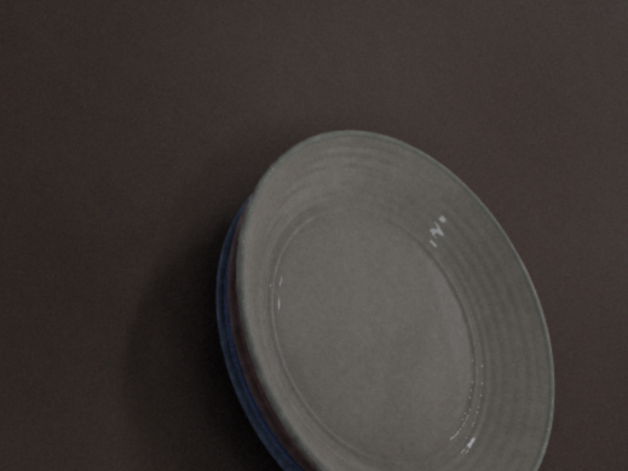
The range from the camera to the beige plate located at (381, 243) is 45 centimeters.
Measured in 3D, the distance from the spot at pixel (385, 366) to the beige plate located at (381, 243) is 7 centimeters.
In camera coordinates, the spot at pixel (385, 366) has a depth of 41 centimeters.
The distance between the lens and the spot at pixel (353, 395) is 40 centimeters.
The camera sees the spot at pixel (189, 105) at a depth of 45 centimeters.
